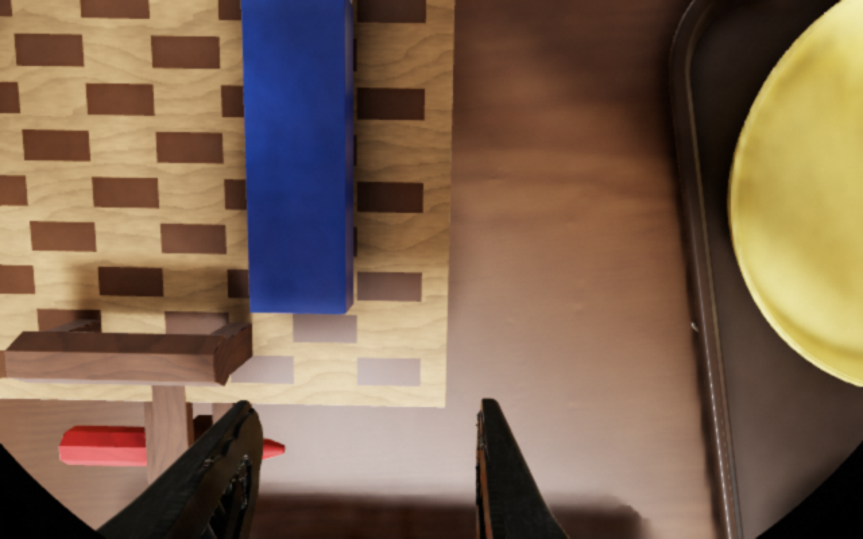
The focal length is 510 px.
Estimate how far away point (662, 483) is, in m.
0.263
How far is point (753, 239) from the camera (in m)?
0.238
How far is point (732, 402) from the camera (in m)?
0.253
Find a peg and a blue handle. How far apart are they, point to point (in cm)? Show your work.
Peg: pixel (78, 448), depth ≈ 20.1 cm
Blue handle: pixel (320, 46), depth ≈ 14.9 cm
Gap in the image plane ≈ 17.1 cm
Depth gap = 20.1 − 14.9 = 5.2 cm
Distance = √(gap in the image plane² + depth gap²) = √(17.1² + 5.2²) = 17.9 cm
